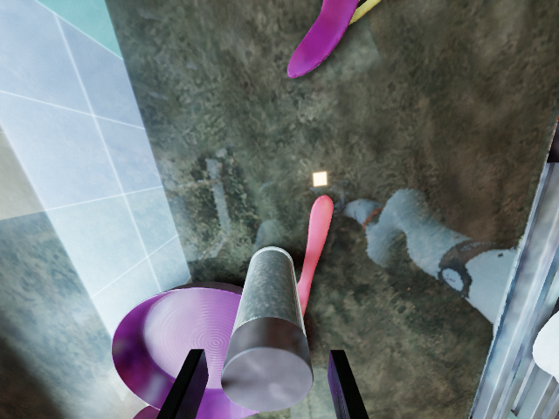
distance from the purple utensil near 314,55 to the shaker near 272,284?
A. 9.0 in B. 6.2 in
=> B
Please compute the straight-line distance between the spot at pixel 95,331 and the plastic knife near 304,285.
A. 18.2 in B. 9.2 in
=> B
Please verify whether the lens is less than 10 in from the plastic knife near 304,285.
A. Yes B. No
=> A
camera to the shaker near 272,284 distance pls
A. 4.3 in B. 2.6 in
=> A
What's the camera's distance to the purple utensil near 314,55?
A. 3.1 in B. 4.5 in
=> B
